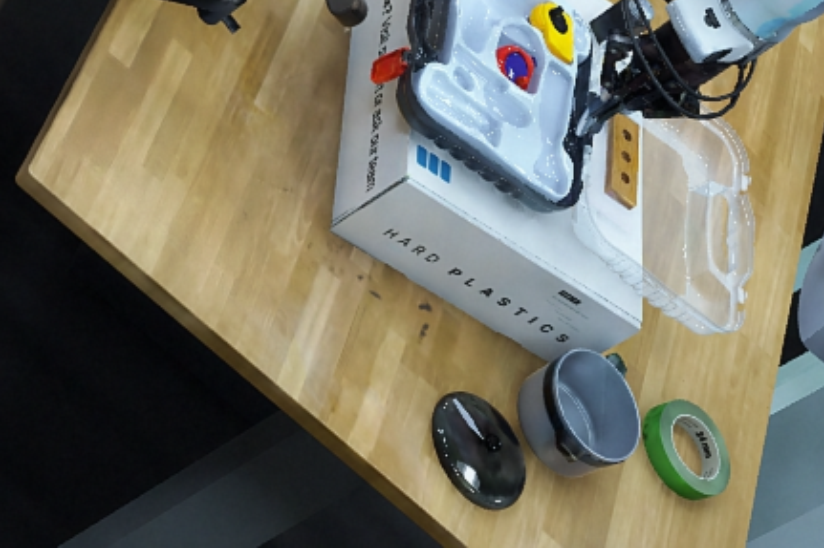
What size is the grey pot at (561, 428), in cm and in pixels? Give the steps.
Actual span ≈ 11.9 cm
Edges: (558, 357), (599, 469)
Apparent span = √((599 − 558)² + (469 − 357)²) = 119 px
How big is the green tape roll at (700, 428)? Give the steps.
Actual span ≈ 10.7 cm
Edges: (670, 401), (702, 498)
Apparent span = √((702 − 670)² + (498 − 401)²) = 102 px
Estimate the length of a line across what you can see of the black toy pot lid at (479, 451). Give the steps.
Actual span ≈ 12.4 cm
Edges: (450, 393), (507, 507)
Apparent span = √((507 − 450)² + (507 − 393)²) = 127 px
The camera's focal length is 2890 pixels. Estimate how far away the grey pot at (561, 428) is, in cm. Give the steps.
Depth = focal length × actual span / apparent span = 2890 × 11.9 / 119 = 289.0 cm
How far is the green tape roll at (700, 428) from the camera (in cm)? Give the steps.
Depth = focal length × actual span / apparent span = 2890 × 10.7 / 102 = 303.2 cm
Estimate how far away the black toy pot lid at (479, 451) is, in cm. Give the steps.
Depth = focal length × actual span / apparent span = 2890 × 12.4 / 127 = 282.2 cm
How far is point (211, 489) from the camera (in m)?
2.93
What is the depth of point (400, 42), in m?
2.94
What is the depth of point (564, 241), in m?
2.92
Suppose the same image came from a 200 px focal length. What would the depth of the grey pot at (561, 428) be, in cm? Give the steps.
Depth = focal length × actual span / apparent span = 200 × 11.9 / 119 = 20.0 cm
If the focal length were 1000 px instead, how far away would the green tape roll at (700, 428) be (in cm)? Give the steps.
Depth = focal length × actual span / apparent span = 1000 × 10.7 / 102 = 104.9 cm
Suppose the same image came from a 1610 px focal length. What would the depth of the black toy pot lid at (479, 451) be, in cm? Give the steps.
Depth = focal length × actual span / apparent span = 1610 × 12.4 / 127 = 157.2 cm
